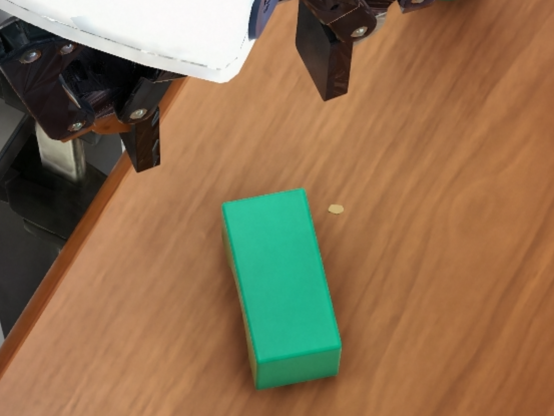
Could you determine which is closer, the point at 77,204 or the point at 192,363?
the point at 192,363

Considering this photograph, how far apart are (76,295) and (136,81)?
203 mm

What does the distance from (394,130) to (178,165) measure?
7.9cm

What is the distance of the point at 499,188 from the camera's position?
0.845 metres

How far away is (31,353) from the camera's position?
2.679 ft

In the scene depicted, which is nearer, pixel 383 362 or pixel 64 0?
pixel 64 0

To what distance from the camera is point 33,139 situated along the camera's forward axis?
0.904 m

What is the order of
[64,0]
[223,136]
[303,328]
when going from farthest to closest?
[223,136], [303,328], [64,0]

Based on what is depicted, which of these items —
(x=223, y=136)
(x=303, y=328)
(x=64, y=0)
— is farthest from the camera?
(x=223, y=136)

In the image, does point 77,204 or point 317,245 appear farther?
point 77,204

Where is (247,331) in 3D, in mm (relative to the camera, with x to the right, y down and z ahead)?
(-10, 42, 798)

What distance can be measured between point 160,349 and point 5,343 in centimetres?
5.5

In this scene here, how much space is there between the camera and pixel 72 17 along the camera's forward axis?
49.0cm

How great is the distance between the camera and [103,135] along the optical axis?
4.259 feet

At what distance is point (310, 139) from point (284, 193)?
4.7cm

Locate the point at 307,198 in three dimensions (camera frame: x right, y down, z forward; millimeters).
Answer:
(11, -3, 842)

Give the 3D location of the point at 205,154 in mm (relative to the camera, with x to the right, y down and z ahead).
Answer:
(-26, -19, 848)

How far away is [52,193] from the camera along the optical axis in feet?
2.954

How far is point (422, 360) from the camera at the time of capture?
818 millimetres

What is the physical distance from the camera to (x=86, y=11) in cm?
48.7

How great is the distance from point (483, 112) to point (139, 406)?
0.545ft

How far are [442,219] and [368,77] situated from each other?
0.202 feet

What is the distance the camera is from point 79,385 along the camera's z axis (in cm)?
81.2
